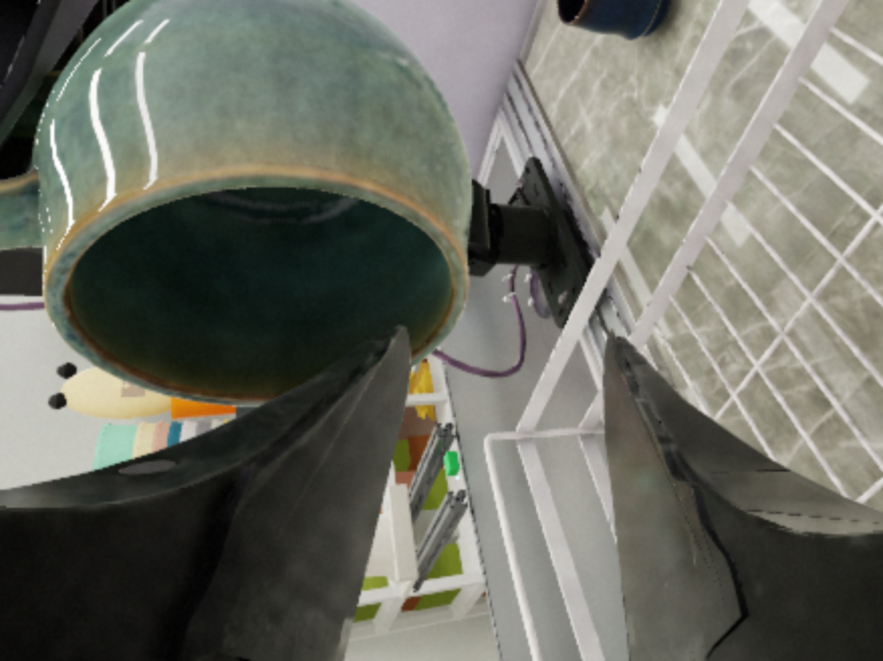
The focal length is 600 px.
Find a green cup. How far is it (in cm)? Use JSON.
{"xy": [232, 226], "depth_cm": 21.0}
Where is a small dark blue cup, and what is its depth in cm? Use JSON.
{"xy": [611, 5], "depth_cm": 47.3}
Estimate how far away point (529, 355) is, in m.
0.738
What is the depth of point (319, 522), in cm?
9.4
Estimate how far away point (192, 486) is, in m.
0.064
